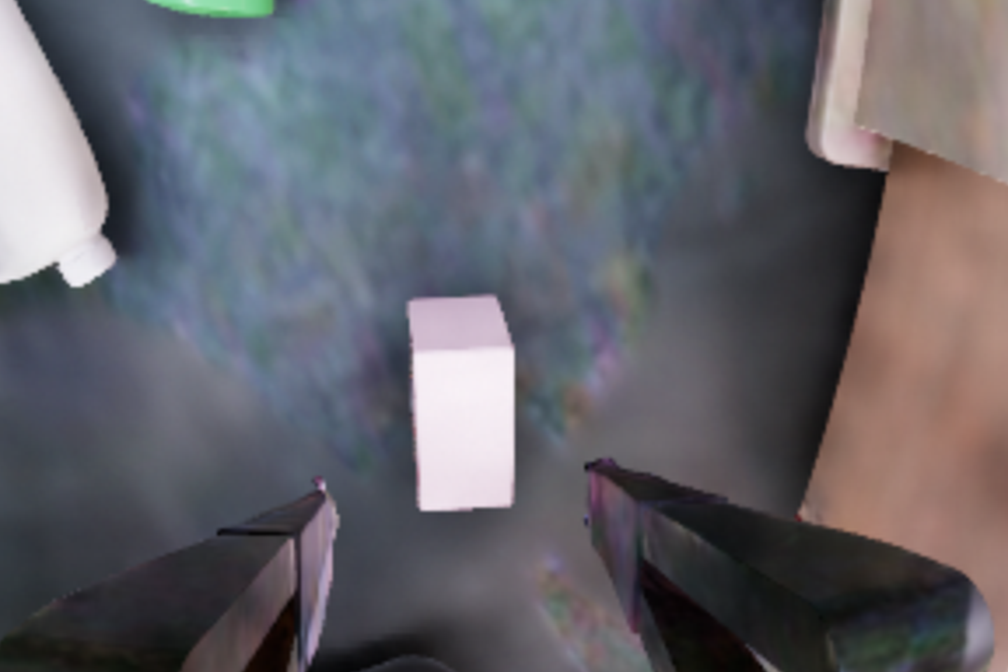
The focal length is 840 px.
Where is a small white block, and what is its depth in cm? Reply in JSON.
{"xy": [463, 376], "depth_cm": 15.8}
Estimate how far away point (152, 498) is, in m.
0.20
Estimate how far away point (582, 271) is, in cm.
18.4
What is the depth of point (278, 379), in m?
0.19
